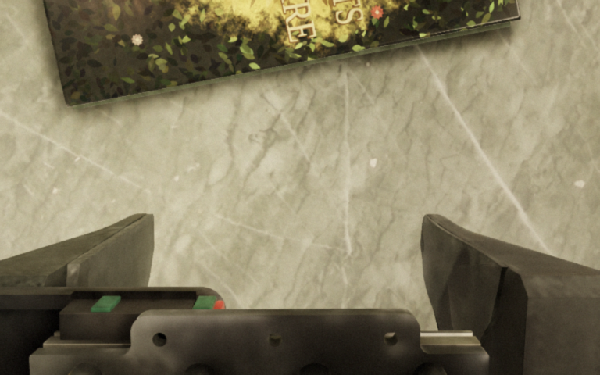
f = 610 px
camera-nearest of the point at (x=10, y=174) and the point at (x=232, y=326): point at (x=232, y=326)
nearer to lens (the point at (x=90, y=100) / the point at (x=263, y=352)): point at (x=263, y=352)
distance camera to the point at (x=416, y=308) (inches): 12.1
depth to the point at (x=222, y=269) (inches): 11.7
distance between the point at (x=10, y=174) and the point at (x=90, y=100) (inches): 2.1
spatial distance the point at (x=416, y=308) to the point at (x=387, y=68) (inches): 4.8
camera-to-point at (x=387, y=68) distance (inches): 11.9
